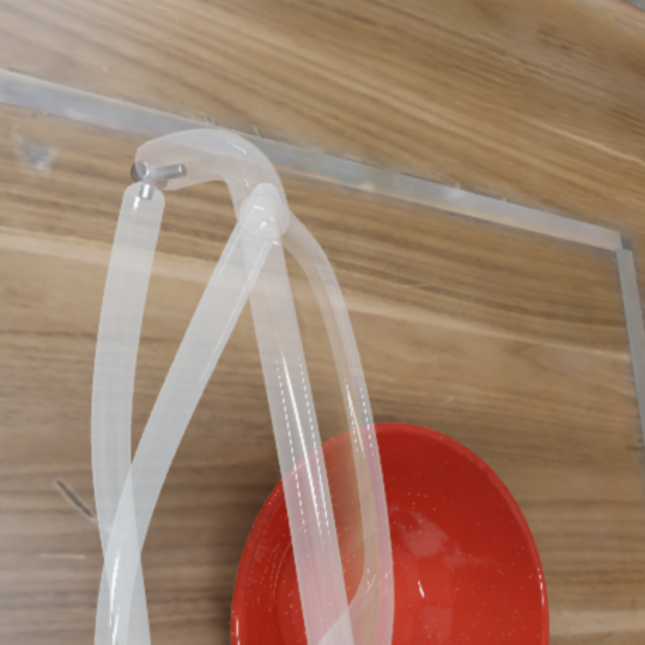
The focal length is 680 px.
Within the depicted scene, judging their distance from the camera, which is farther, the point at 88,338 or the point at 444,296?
the point at 444,296

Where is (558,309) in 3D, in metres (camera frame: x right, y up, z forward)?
(0.164, 0.010, 0.472)

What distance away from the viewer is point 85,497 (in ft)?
0.999

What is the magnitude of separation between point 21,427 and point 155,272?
0.317ft

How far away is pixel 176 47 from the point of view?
0.385 metres

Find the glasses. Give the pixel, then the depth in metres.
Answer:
(340, 616), 0.057 metres

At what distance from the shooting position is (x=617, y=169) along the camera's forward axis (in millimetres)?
545

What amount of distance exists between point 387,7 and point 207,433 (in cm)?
32.5

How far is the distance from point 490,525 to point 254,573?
128mm

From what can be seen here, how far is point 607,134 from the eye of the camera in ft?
1.809

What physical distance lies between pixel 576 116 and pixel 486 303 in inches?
8.07

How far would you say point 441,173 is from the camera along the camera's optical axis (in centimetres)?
45.4

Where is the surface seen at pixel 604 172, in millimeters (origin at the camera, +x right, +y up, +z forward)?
(225, 120, 536)

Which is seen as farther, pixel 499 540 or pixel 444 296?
pixel 444 296

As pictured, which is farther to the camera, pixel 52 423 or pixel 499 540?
pixel 499 540

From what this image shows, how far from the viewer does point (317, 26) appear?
43.8 cm

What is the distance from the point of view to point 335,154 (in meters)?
0.418

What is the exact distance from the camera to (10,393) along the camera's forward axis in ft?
0.988
